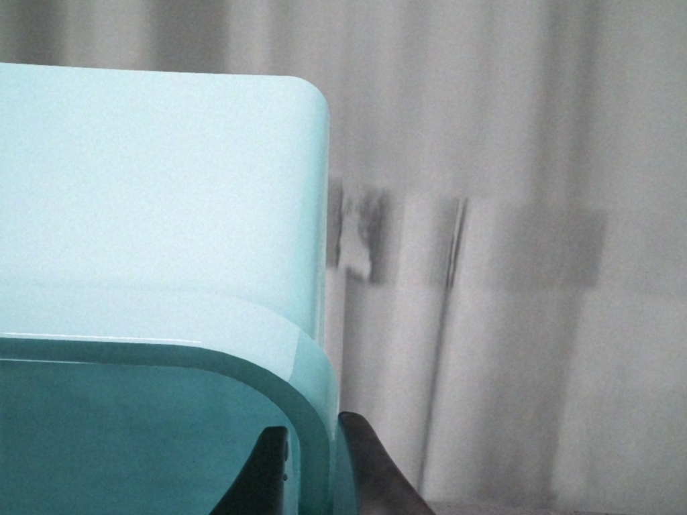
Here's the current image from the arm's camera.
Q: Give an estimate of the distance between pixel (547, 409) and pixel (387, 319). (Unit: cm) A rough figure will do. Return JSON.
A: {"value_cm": 14}
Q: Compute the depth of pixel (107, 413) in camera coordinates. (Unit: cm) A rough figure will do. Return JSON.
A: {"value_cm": 25}
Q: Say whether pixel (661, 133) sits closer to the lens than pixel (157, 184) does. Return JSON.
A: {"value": false}
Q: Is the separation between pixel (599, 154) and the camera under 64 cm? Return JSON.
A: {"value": true}
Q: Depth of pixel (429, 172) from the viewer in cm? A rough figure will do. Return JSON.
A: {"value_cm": 48}
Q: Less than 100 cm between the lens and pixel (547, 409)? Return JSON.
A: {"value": true}
